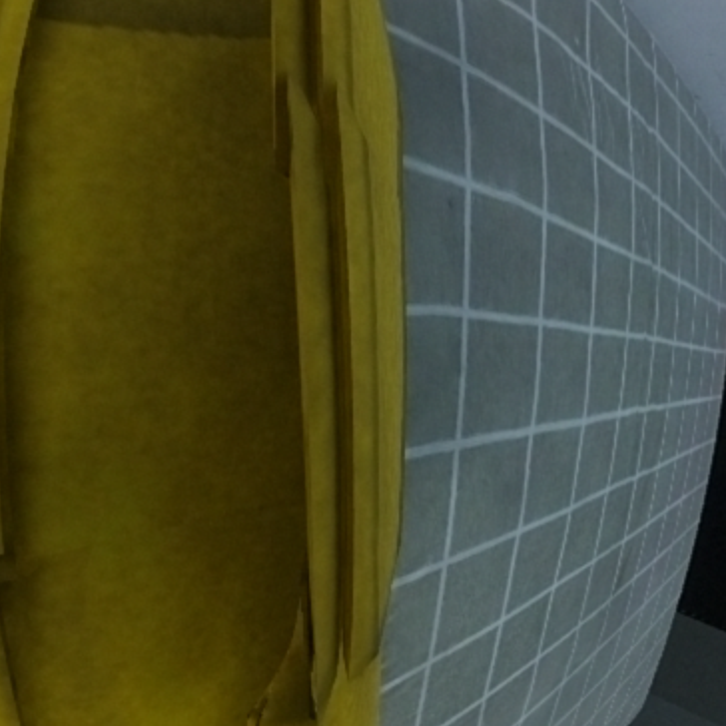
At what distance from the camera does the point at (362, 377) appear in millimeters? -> 65
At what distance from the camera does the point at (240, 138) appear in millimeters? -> 110
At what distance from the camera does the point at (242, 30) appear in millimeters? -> 108
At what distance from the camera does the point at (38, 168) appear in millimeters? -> 83
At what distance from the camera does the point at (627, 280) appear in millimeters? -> 269
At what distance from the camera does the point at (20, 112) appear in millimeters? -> 80
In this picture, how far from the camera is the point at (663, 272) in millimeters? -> 312
